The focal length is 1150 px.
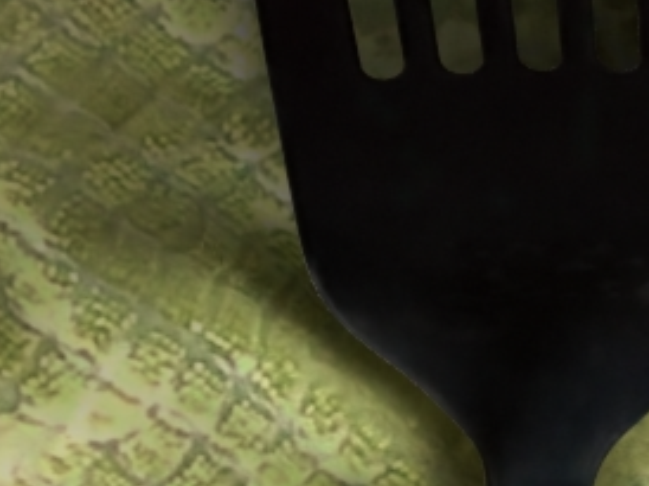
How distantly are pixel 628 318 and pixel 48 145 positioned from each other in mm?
85

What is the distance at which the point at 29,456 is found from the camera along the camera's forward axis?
0.165 m

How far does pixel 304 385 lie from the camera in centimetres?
17.1

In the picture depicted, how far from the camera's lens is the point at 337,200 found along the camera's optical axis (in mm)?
146

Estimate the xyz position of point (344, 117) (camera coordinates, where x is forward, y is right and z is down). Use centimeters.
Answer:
(15.2, 0.3, -1.6)

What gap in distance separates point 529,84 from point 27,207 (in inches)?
2.82

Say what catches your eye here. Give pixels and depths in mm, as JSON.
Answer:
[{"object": "spatula", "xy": [422, 226], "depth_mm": 144}]

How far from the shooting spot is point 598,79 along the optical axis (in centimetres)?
15.4

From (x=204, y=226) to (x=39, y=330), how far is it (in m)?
0.028

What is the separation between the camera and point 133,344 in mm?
164

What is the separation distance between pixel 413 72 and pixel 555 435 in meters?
0.052

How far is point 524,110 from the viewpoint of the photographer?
15.2 centimetres

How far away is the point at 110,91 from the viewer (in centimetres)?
17.0

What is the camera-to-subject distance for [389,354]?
0.147 meters

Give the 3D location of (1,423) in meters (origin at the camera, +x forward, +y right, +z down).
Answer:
(0.161, -0.046, 0.025)
